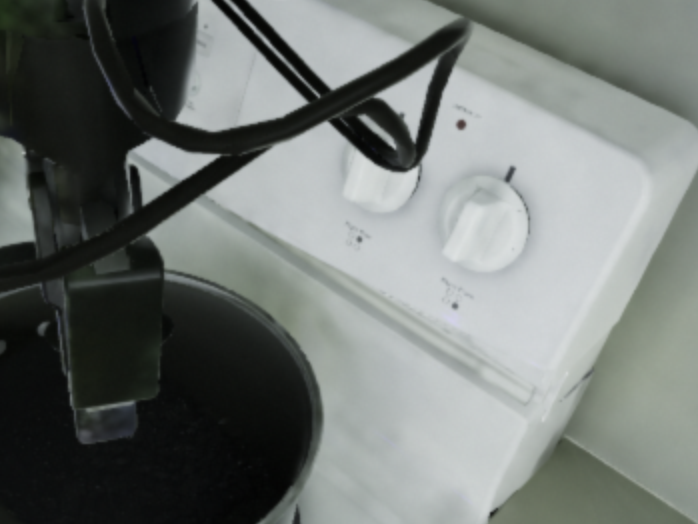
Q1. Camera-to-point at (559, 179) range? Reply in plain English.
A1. The point at (559, 179) sits about 438 millimetres away.

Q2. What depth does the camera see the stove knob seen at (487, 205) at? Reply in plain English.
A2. Around 434 millimetres.

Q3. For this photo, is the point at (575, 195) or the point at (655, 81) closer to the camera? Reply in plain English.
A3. It looks like the point at (575, 195) is nearer.

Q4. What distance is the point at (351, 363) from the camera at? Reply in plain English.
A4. Maybe 575 millimetres.

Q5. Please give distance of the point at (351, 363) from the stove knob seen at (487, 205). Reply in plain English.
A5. The distance is about 188 millimetres.

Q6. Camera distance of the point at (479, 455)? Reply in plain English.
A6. Depth: 530 millimetres.

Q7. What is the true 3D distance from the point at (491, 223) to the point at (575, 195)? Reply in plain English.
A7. They're about 45 millimetres apart.

